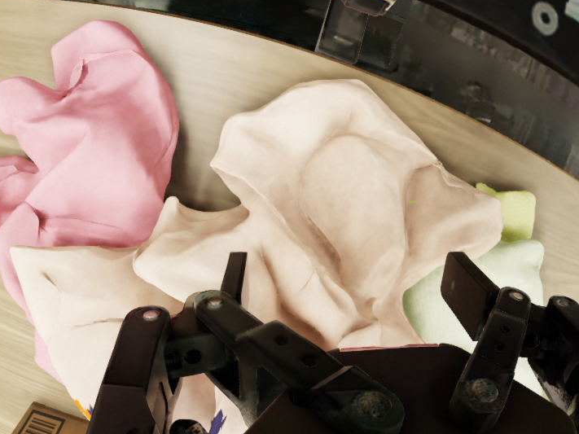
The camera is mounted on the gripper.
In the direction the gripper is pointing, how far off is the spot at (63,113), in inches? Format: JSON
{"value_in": 1.4}
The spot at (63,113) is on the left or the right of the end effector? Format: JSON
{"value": "left"}
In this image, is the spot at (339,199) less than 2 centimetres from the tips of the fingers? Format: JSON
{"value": false}
